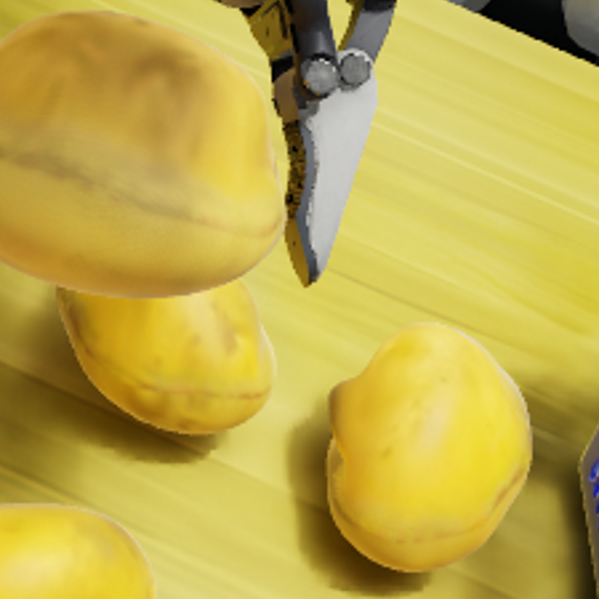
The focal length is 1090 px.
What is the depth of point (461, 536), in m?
0.354
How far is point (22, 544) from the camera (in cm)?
25.5
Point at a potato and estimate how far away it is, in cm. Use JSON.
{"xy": [126, 195], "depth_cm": 22.9}
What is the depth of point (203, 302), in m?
0.366
